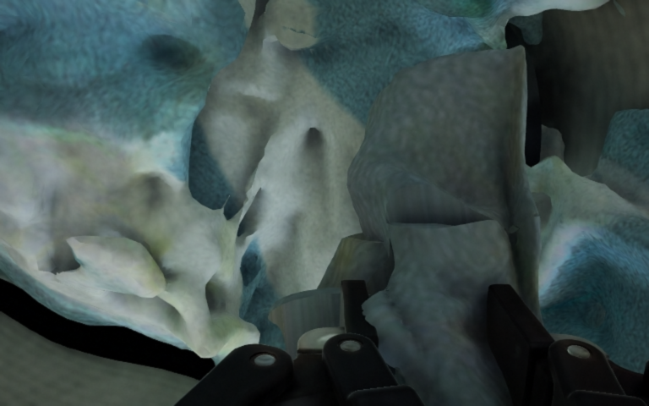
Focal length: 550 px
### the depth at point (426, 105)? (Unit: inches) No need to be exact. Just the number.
8

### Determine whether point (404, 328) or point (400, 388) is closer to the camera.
point (400, 388)

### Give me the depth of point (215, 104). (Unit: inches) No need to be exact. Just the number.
10

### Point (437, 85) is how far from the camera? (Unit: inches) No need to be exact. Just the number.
8

